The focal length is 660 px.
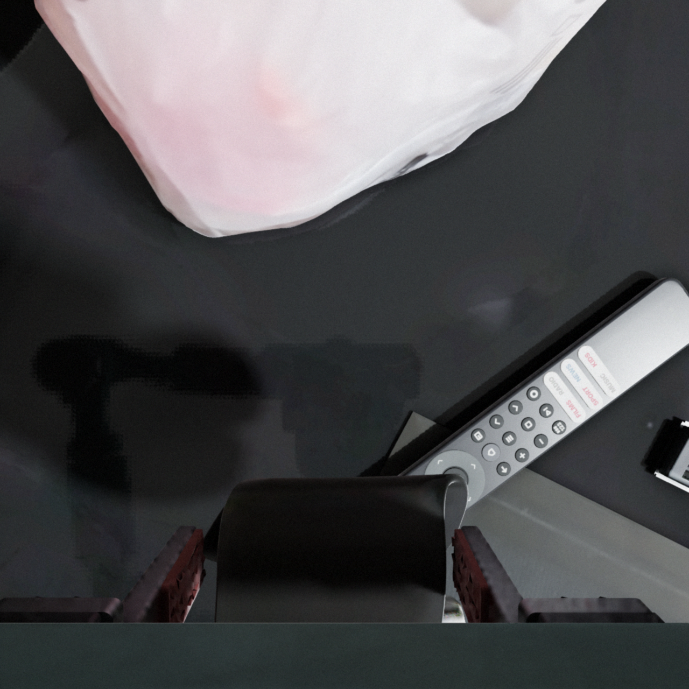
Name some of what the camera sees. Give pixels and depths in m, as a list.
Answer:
- large remote [575,390]: 0.346 m

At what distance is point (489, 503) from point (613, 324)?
116mm

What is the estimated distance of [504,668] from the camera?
0.350ft

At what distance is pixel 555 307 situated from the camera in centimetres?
35.9

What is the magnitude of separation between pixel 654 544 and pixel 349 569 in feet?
0.814

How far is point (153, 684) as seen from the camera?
102 millimetres

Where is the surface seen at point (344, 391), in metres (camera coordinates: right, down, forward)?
(0.000, 0.025, 0.362)

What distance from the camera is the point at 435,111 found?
0.266 meters

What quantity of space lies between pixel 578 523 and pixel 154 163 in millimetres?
286

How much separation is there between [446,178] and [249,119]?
0.486ft

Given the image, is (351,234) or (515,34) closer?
(515,34)

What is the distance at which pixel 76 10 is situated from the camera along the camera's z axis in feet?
0.755

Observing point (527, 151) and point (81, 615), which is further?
point (527, 151)

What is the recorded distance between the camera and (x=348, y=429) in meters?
0.364

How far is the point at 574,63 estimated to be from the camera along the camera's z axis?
347mm

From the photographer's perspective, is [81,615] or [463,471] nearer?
[81,615]

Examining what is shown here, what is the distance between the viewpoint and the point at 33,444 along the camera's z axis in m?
0.365

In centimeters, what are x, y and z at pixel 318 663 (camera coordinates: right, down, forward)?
(-0.4, 5.2, 10.8)
